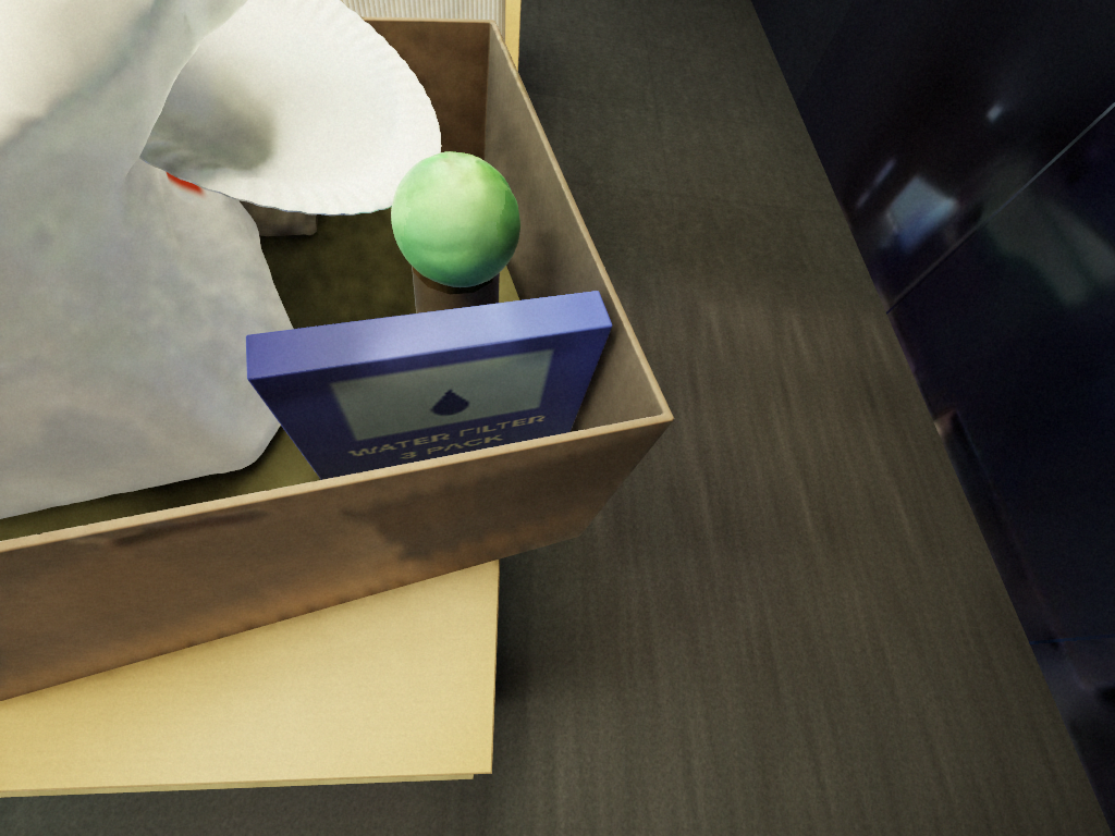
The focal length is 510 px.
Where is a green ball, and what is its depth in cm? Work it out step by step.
Location: (448, 213)
Endpoints: (399, 247), (511, 191)
Span in pixels = √((511 − 399)² + (247 − 191)²) = 125 px
Actual span ≈ 7.4 cm
Distance from the camera = focal length × actual span / span in pixels = 510 × 7.4 / 125 = 30.2 cm
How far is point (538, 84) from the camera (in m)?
2.093
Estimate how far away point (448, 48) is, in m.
0.423
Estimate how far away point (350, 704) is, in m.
0.412
